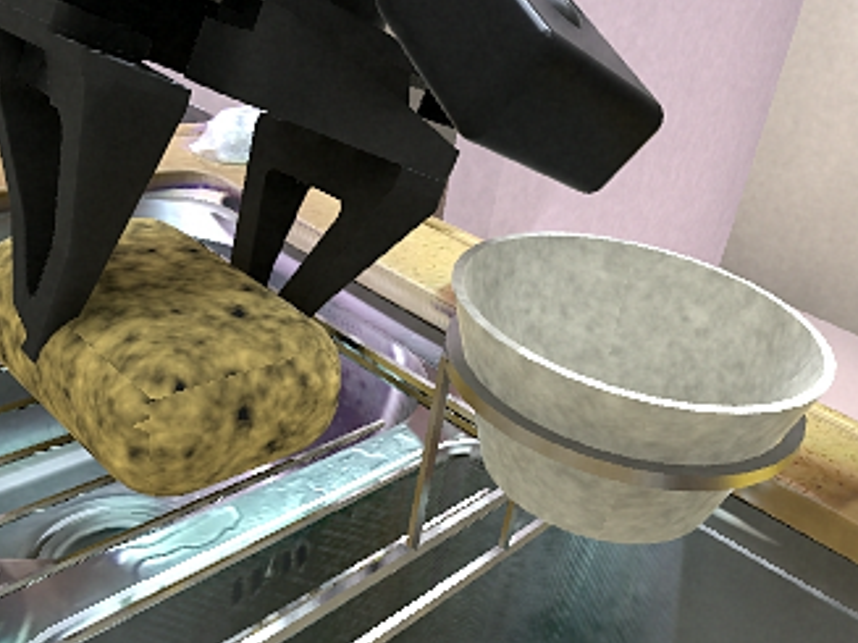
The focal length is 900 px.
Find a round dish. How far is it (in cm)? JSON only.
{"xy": [691, 339], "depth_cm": 19.6}
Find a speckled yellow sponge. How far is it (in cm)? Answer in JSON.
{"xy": [166, 421], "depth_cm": 18.8}
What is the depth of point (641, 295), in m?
0.20
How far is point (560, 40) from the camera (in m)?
0.14
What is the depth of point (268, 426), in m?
0.21
